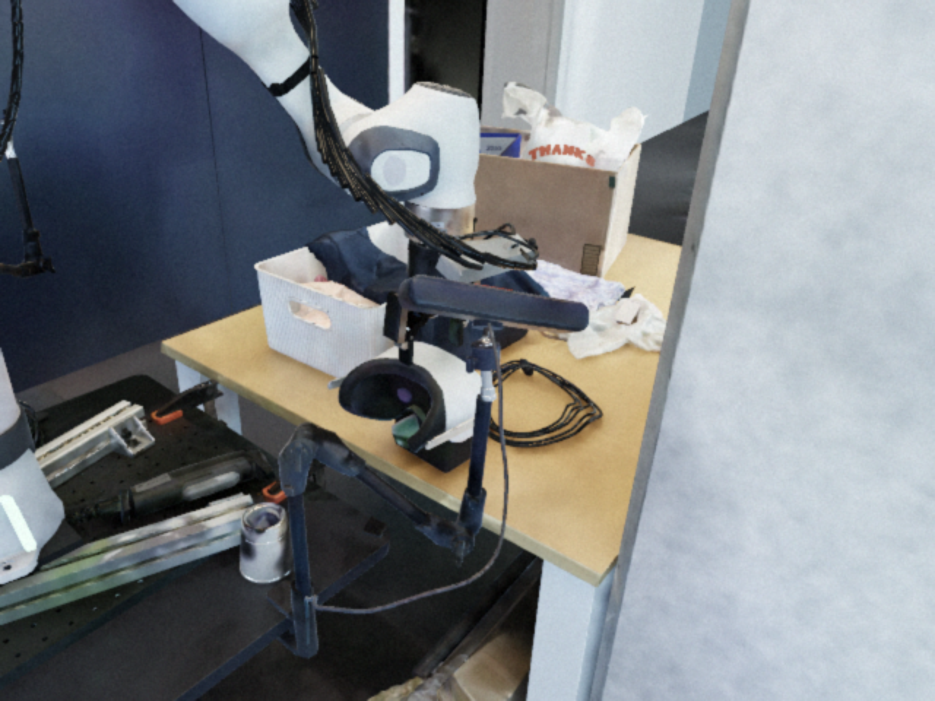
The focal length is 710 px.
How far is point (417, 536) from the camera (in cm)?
200.9
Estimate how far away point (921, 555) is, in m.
0.618
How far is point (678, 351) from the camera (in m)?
0.688
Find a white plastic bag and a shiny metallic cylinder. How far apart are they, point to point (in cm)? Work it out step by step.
White plastic bag: pixel (560, 148), depth: about 160.4 cm
Shiny metallic cylinder: pixel (257, 552), depth: about 78.7 cm
Gap across the image: about 81.7 cm
Depth gap = 160.4 - 78.7 = 81.7 cm
Straight-line distance = sqrt(gap across the image^2 + depth gap^2) = sqrt(81.7^2 + 81.7^2) = 115.5 cm
